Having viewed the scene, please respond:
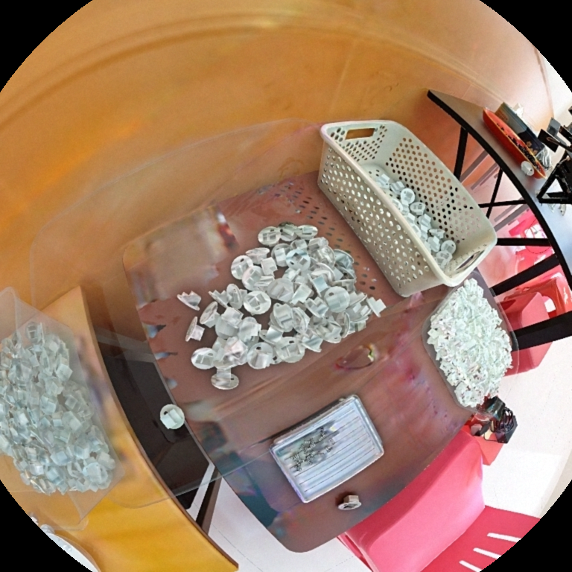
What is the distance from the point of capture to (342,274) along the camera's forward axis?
1.059 ft

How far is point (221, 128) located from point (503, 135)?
54.4cm

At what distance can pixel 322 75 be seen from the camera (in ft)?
0.759

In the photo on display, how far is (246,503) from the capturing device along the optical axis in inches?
8.69

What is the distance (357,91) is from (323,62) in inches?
3.79

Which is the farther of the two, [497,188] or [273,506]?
[497,188]

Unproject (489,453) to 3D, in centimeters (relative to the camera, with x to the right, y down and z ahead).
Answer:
(64.1, 52.7, 41.5)

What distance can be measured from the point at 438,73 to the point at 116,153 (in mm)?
581

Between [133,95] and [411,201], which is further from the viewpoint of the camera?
[411,201]

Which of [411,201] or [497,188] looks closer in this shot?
[411,201]

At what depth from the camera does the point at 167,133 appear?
0.213 meters

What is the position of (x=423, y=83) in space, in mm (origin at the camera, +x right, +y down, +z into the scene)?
(274, -405, 294)

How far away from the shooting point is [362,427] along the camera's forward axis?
26.4 cm

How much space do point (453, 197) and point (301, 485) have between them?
20.87 inches

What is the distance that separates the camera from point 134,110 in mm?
162

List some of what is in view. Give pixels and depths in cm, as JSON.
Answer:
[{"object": "white perforated plastic basket", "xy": [395, 129], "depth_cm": 37.7}]

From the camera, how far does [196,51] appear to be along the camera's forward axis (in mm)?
139

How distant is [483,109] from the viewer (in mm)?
302
